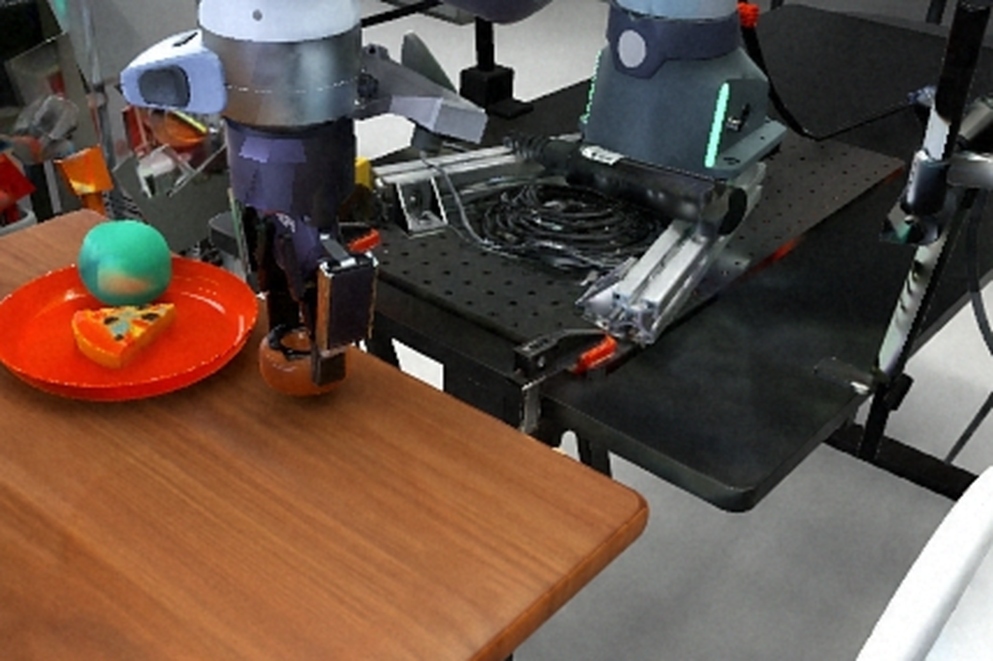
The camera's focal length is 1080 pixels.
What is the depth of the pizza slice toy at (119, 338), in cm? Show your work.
True size ≈ 5.5 cm
Opposite edges: (77, 343), (159, 334)
Size in the image = √((159 − 77)² + (343 − 334)²) = 82 px
Depth = focal length × true size ÷ size in the image = 1080 × 5.5 ÷ 82 = 72.4 cm
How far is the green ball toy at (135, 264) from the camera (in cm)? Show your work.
True size ≈ 6.4 cm
Opposite edges: (79, 264), (171, 264)
Size in the image = 171 − 79 = 92 px
Depth = focal length × true size ÷ size in the image = 1080 × 6.4 ÷ 92 = 75.1 cm
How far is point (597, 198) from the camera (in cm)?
104.4
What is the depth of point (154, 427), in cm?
69.9
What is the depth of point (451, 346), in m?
0.881
